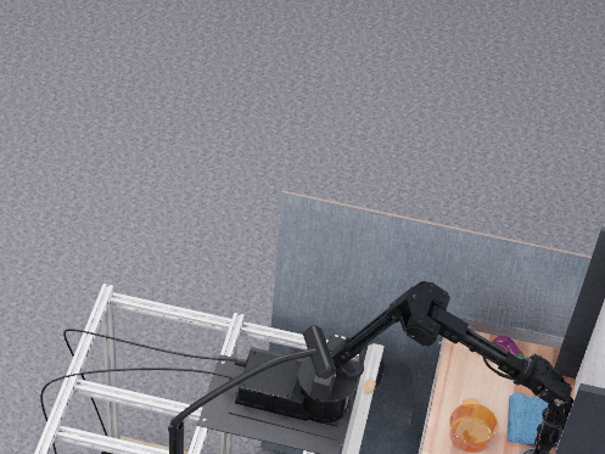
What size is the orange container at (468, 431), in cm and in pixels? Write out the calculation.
True size: about 9.2 cm
Opposite edges: (457, 447), (486, 406)
Size in the image = sqrt((486 - 457)^2 + (447 - 406)^2) = 50 px
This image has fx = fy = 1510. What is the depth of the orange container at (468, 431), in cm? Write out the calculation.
Depth = focal length * true size / size in the image = 1510 * 9.2 / 50 = 277.8 cm
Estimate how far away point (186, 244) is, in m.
3.729
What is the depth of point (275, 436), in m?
2.667
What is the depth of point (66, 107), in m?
4.003
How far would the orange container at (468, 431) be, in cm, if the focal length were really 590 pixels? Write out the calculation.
Depth = focal length * true size / size in the image = 590 * 9.2 / 50 = 108.6 cm
